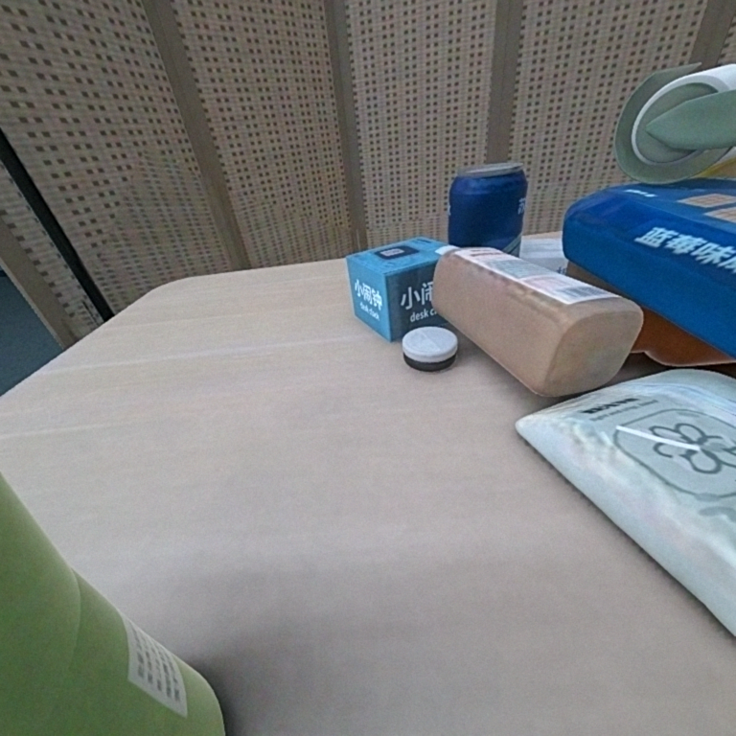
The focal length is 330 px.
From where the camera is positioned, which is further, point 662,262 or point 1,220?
point 1,220

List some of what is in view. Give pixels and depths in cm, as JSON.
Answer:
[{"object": "lint roller", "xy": [672, 141], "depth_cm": 19.5}, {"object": "round disc", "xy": [436, 356], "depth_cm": 23.9}, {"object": "light brown drink bottle", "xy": [574, 328], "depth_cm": 15.9}]

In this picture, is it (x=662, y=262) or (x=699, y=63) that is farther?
(x=699, y=63)

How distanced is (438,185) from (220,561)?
1267 millimetres

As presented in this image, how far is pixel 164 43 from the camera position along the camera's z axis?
71.8 centimetres

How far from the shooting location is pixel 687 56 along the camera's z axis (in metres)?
0.877

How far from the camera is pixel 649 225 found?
0.182 m

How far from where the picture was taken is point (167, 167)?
2.461 ft

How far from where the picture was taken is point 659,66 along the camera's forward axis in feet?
2.942

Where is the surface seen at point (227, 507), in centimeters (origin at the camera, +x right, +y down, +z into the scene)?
(-7.4, 7.3, 17.3)

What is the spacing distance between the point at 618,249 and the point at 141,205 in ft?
2.796

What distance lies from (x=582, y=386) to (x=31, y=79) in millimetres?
868

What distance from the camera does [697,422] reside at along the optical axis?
14.3 centimetres

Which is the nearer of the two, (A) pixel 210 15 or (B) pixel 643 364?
(B) pixel 643 364

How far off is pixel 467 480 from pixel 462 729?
3.52 inches

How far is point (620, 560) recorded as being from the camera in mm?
131

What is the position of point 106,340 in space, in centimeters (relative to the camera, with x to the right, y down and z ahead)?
(-29.4, -3.1, 37.2)

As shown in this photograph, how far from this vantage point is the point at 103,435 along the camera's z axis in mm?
234
